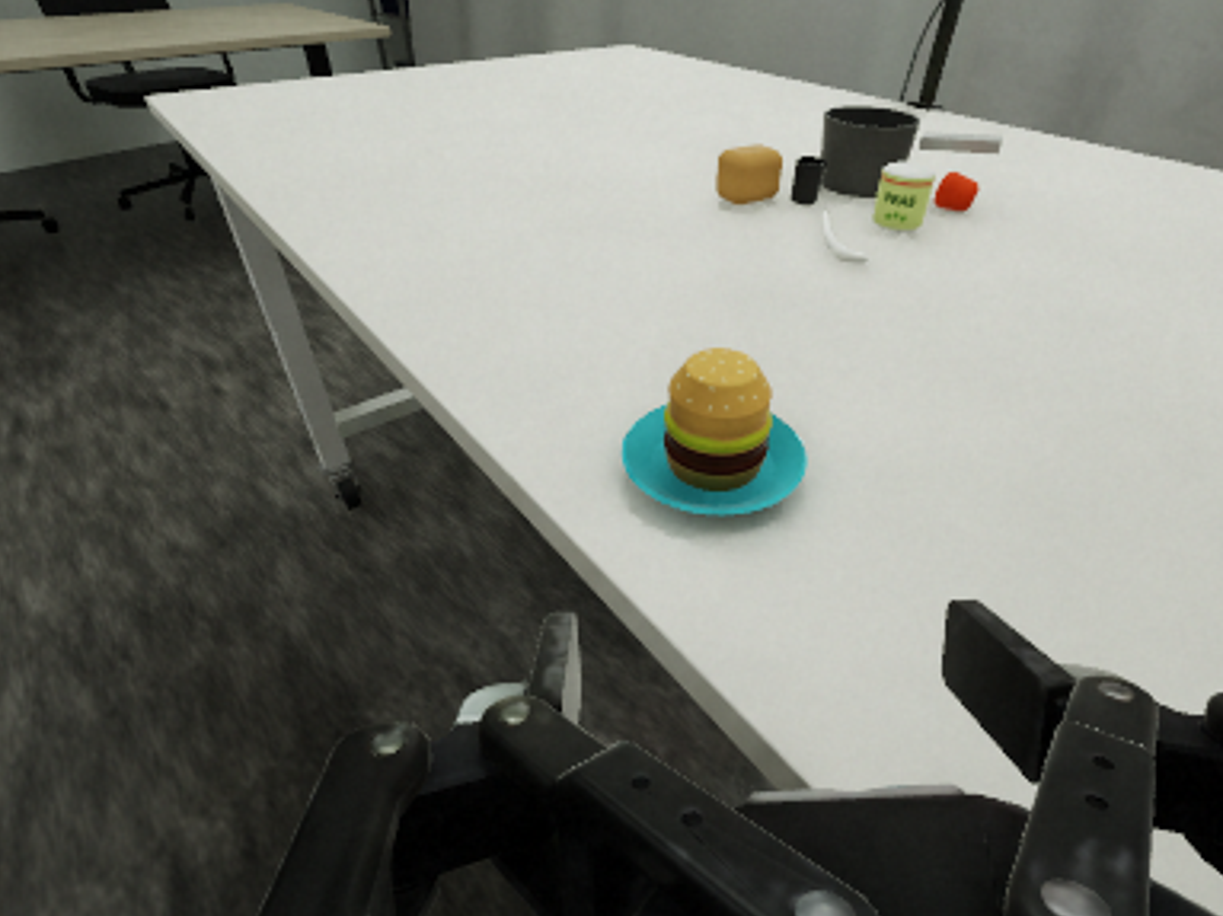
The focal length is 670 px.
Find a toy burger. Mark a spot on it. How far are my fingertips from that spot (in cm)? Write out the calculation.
Where the fingertips would meet: pixel (753, 618), depth ≈ 16.9 cm
Toy burger: pixel (707, 397), depth ≈ 30.6 cm
Forward = object depth − fingertip depth = 30.6 − 16.9 = 13.7 cm
Right of the fingertips ≈ 0.0 cm
Down from the fingertips ≈ -6.9 cm
Total distance = √(forward² + right² + down²) = √(13.7² + 0.0² + (-6.9)²) = 15.3 cm
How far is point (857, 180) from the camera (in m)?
0.69
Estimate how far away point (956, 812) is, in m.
0.09
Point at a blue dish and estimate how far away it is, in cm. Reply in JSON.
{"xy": [790, 458], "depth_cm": 34.9}
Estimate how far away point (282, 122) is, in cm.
91.5
